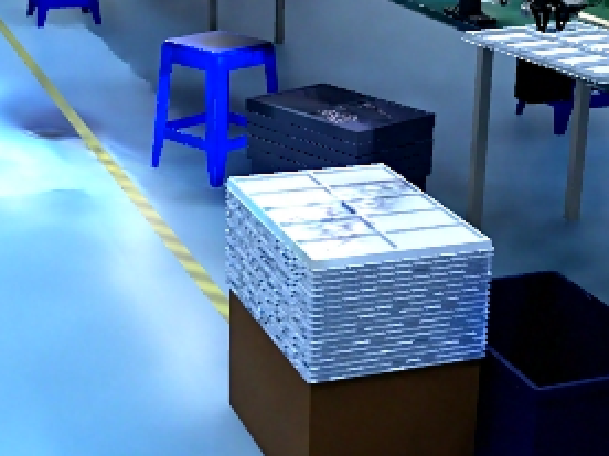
1. How far is it from the compartment tray at (x=590, y=56) over to the surface at (x=276, y=98)?
Roughly 1.43 meters in a straight line.
2. What is the distance between the surface at (x=296, y=225) and the blue plastic stool at (x=228, y=49), measured point to point?
About 2.08 meters.
3. Report the depth value at the compartment tray at (x=590, y=56).
Around 3.10 meters.
4. What is the distance between the camera and the blue plastic stool at (x=228, y=49)?
Estimated at 4.67 meters.
5. what is distance of the surface at (x=577, y=353) to the camera
I'd estimate 3.12 meters.
6. What is the distance between the camera and the surface at (x=446, y=357)?
About 2.68 meters.
7. Can you tell how far the surface at (x=296, y=225) is from the camera?
2.70 meters.
